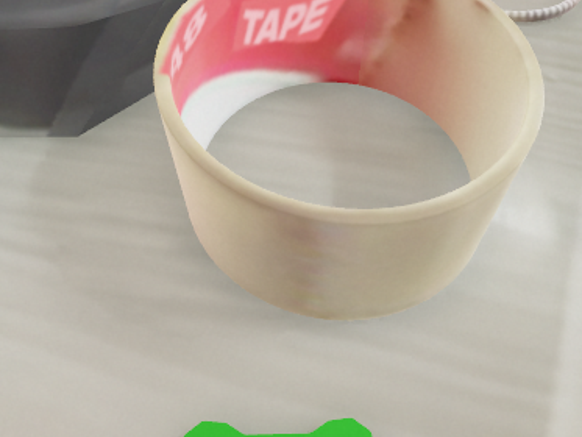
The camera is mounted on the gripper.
**Distance between point (390, 247) and the beige tape roll at (414, 21) please**
Around 3.0 inches, point to point.

**How far is the beige tape roll at (414, 21) from where the picture was taken?**
The beige tape roll at (414, 21) sits about 6.0 inches away.

**Report the point-to-point distance between point (395, 298) and point (429, 17).**
Just about 3.0 inches.

**Point (237, 44) — depth?**
The depth is 6.1 inches.

**Can you tell me which is farther away, point (81, 85) or point (390, 247)?**
Point (81, 85).

**Give me the range from the camera to point (445, 248).**
Approximately 4.6 inches.

**So how far away from us is point (429, 17) in this picture?**
5.8 inches.

